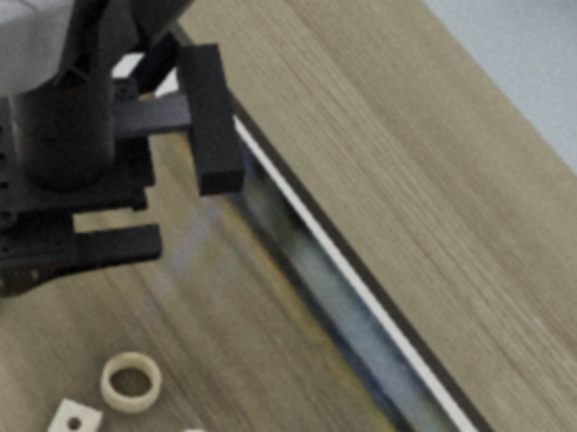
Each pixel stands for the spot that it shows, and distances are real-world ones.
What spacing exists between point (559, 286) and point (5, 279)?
0.357 m

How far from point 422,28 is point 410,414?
0.940 feet

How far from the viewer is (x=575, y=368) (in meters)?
0.791

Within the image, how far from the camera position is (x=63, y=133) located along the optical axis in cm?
67.1

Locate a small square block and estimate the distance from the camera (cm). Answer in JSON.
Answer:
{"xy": [76, 414], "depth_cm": 84.0}

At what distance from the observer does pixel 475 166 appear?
874mm

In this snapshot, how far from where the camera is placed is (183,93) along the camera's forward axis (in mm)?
742

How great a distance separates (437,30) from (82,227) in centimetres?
30.5

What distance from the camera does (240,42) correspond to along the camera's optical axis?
2.960 ft

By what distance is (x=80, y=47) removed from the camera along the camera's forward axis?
0.600m

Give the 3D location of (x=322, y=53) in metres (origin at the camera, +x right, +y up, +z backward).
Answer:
(0.024, 0.118, -0.911)

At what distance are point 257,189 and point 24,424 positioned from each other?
10.79 inches

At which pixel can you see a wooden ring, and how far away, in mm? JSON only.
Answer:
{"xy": [137, 405], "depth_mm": 856}

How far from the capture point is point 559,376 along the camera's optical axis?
785mm

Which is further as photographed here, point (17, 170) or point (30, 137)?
point (17, 170)

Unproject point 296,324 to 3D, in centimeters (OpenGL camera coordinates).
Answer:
(0.6, -8.0, -93.1)

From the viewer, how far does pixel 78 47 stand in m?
0.597

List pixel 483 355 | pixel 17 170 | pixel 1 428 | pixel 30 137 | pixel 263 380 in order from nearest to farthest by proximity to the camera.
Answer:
pixel 30 137 → pixel 17 170 → pixel 483 355 → pixel 1 428 → pixel 263 380

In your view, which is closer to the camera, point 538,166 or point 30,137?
point 30,137
